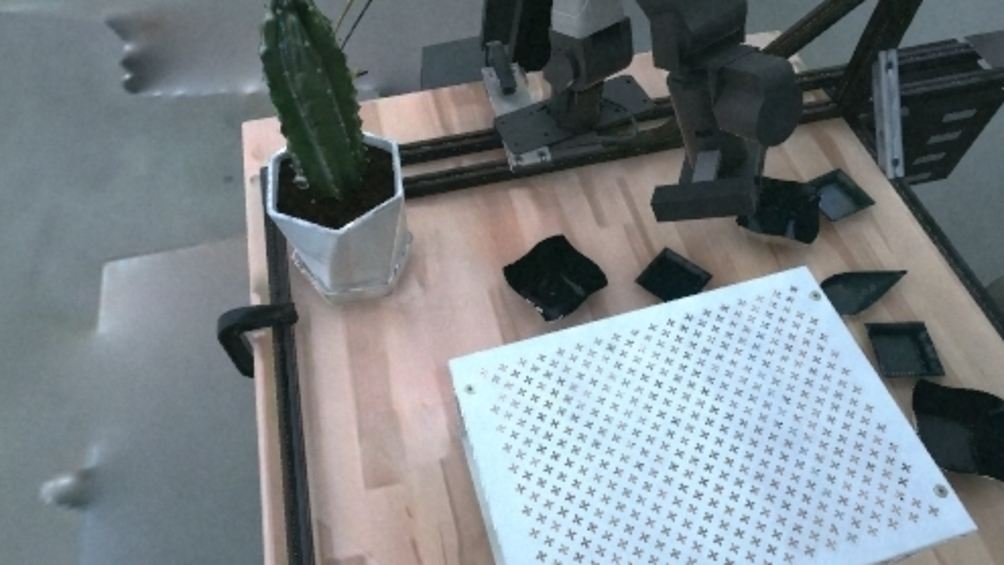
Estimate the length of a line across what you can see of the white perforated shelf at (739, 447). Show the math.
Physical size ≈ 32.3 cm
Opposite edges: (483, 518), (896, 404)
Apparent size = √((896 − 483)² + (518 − 404)²) = 428 px
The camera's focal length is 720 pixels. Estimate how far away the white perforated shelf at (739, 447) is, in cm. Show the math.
Distance = focal length × physical size / apparent size = 720 × 32.3 / 428 = 54.3 cm
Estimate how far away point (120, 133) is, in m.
2.13
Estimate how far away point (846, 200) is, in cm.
85.3
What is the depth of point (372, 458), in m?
0.69
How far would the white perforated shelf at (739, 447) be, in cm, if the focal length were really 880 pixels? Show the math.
Distance = focal length × physical size / apparent size = 880 × 32.3 / 428 = 66.4 cm
